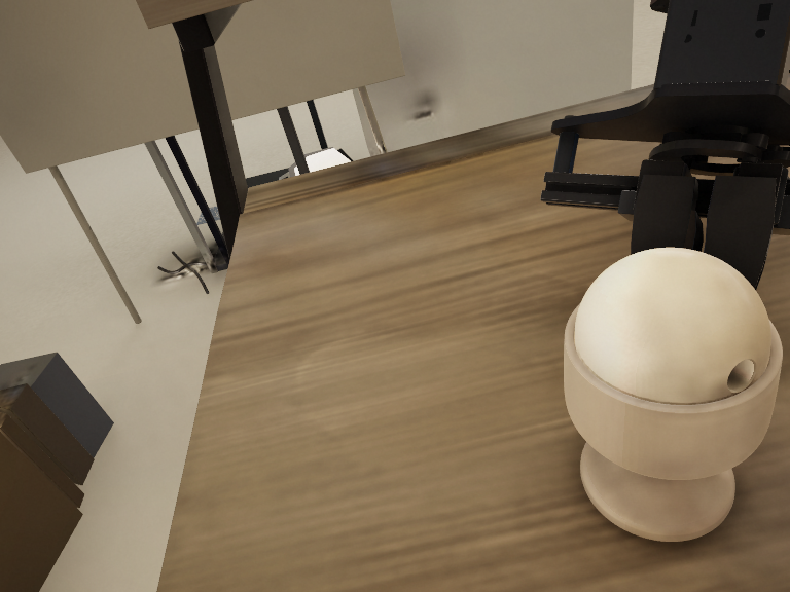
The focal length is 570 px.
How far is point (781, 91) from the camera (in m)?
0.137
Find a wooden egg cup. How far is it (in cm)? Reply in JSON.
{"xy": [654, 485], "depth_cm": 15.6}
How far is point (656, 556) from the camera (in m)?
0.153
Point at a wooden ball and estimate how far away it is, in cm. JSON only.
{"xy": [646, 338], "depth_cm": 12.0}
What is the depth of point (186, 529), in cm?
19.2
